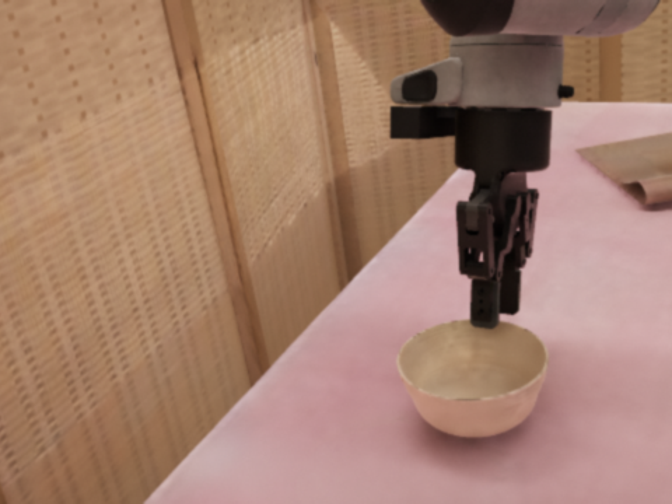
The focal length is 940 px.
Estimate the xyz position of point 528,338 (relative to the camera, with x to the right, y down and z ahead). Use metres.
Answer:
(0.153, 0.068, 0.747)

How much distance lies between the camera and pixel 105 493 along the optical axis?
42.64 inches

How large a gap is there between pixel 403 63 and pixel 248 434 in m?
1.014

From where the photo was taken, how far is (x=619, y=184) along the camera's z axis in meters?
1.116

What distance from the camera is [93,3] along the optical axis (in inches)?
39.65

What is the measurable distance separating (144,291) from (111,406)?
14.0 cm

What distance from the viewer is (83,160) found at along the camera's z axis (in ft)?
3.321

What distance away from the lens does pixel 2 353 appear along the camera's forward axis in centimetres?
93.2

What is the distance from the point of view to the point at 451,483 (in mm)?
681

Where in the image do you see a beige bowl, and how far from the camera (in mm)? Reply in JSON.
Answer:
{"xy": [462, 387], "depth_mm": 773}

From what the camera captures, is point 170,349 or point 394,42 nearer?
point 170,349

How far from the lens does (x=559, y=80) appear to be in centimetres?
71.5

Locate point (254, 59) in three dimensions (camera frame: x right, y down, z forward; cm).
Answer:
(-12.0, -28.3, 138.0)

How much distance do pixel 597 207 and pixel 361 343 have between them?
370 millimetres

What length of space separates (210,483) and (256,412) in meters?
0.092

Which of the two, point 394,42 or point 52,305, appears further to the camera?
point 394,42

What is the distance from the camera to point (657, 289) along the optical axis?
892mm
